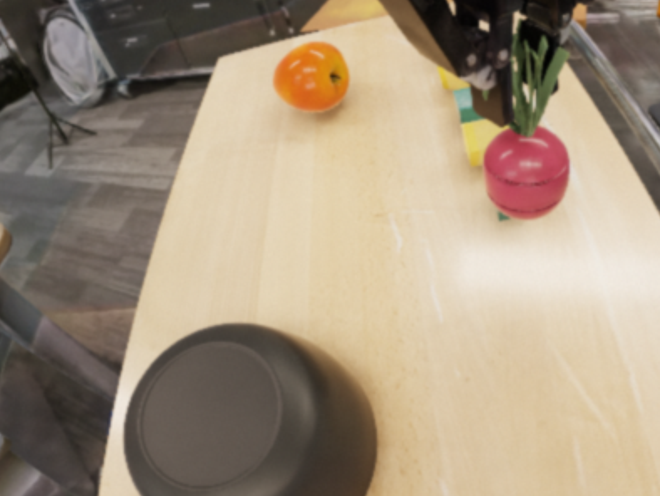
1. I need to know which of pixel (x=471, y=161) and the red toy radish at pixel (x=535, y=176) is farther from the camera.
Pixel (x=471, y=161).
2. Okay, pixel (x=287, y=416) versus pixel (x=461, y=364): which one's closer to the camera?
Pixel (x=287, y=416).
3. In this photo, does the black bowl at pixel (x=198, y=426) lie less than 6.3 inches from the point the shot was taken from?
No.
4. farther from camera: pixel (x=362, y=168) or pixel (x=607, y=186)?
Pixel (x=362, y=168).
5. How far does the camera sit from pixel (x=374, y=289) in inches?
About 15.1 inches.
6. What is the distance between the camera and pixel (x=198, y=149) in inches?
About 22.5 inches.
